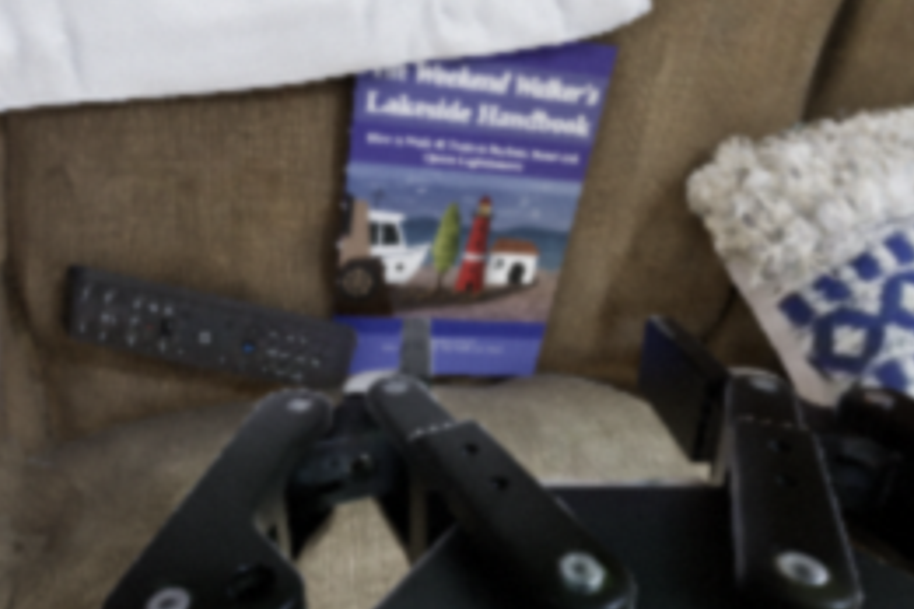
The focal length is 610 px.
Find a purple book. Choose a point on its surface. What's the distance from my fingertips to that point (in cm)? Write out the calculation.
Where the fingertips would meet: at (534, 343), depth ≈ 17.1 cm
Purple book: at (411, 225), depth ≈ 39.0 cm
Ahead = object depth − fingertip depth = 39.0 − 17.1 = 21.9 cm
Right of the fingertips ≈ -3.2 cm
Down from the fingertips ≈ -6.6 cm
Straight-line distance = √(ahead² + right² + down²) = √(21.9² + (-3.2)² + (-6.6)²) = 23.1 cm
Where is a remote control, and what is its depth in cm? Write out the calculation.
Position in the image: (148, 316)
Opposite edges: (63, 299), (350, 360)
Size in pixels = √((350 − 63)² + (360 − 299)²) = 293 px
Physical size ≈ 17.6 cm
Distance = focal length × physical size ÷ size in pixels = 610 × 17.6 ÷ 293 = 36.6 cm
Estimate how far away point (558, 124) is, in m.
0.38
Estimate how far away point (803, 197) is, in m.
0.36
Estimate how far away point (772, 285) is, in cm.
37.2
